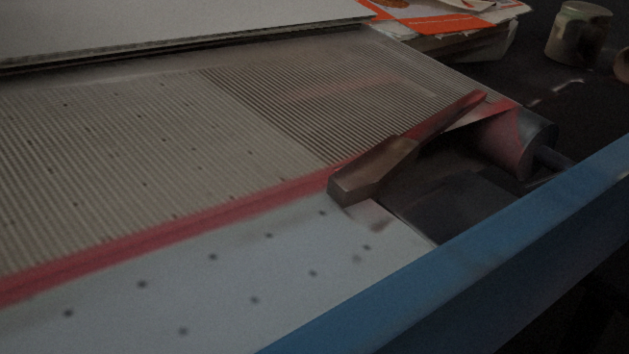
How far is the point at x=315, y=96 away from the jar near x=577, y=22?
roughly 0.899 metres
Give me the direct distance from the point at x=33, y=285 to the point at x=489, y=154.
roughly 0.516 metres
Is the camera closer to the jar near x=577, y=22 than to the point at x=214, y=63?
no
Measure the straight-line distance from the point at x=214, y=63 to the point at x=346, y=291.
roughly 0.388 metres
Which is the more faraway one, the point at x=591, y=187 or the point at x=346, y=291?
the point at x=591, y=187
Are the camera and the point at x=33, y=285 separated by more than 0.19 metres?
yes
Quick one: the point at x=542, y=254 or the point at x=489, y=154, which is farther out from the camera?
the point at x=489, y=154
